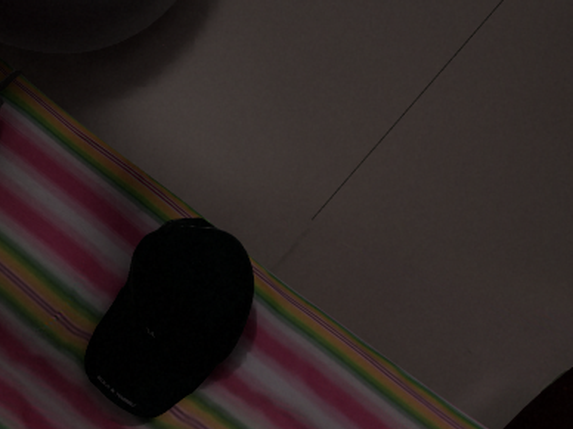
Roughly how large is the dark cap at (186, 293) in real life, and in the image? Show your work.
Actual span ≈ 26.4 cm
Endpoints: (128, 411), (219, 228)
Apparent span = √((219 − 128)² + (411 − 228)²) = 204 px
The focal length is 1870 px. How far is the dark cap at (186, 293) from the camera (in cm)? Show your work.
Distance = focal length × actual span / apparent span = 1870 × 26.4 / 204 = 242.0 cm
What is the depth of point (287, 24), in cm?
308.6
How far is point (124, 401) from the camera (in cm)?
242.8
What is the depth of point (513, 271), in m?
3.02
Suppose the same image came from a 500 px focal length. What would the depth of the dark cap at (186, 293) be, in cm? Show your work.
Distance = focal length × actual span / apparent span = 500 × 26.4 / 204 = 64.7 cm
